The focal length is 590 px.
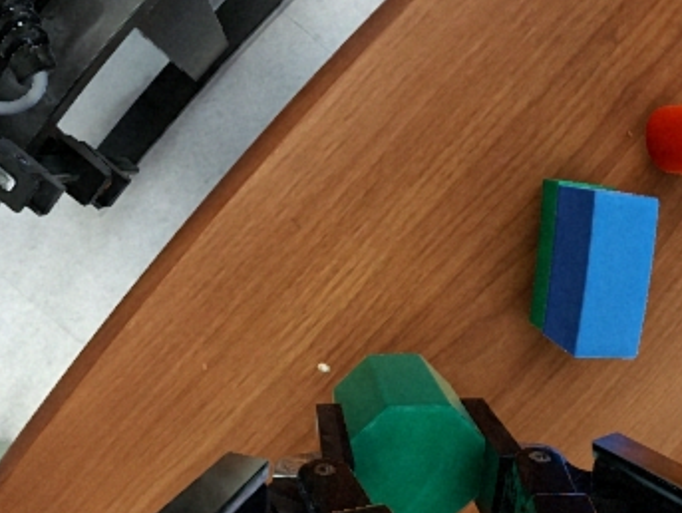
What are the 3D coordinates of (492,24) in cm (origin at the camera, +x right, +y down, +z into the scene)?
(6.2, -9.4, 22.1)

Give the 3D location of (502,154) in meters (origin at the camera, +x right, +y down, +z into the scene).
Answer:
(0.065, -0.042, 0.229)

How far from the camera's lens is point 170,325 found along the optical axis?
0.736 ft

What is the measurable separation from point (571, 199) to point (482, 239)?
0.138ft

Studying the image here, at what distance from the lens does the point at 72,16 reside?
238mm

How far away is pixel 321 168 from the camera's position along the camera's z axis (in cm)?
22.2

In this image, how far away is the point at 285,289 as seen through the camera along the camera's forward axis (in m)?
0.228

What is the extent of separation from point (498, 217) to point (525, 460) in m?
0.129

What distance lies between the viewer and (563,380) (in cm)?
24.9

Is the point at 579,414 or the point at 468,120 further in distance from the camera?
the point at 579,414

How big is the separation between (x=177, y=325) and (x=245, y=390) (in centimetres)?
3.9

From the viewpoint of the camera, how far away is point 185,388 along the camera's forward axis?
229 millimetres

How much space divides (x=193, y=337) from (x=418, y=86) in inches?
5.22

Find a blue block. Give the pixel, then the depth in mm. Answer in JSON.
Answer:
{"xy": [595, 281], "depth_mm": 195}

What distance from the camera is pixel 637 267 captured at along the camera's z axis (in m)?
0.196

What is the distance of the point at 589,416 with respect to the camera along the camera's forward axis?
0.833 feet

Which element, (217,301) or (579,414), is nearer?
(217,301)

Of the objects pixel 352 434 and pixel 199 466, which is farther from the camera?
pixel 199 466
